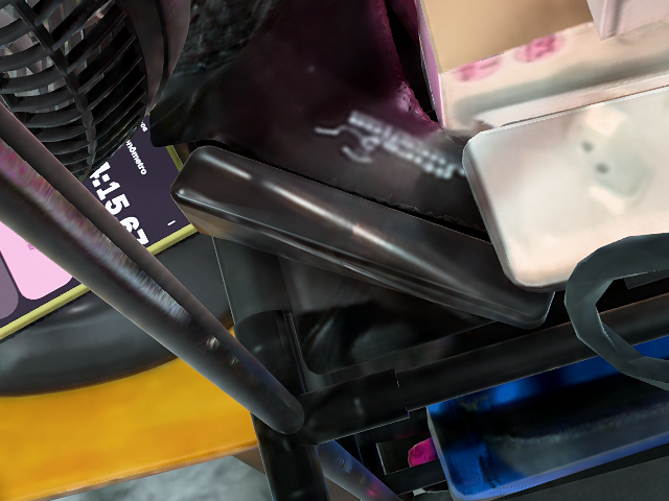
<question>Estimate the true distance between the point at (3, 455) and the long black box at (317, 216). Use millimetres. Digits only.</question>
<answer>295</answer>
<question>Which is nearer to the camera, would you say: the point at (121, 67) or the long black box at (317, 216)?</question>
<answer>point at (121, 67)</answer>
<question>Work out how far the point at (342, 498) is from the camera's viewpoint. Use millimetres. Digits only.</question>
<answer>1021</answer>
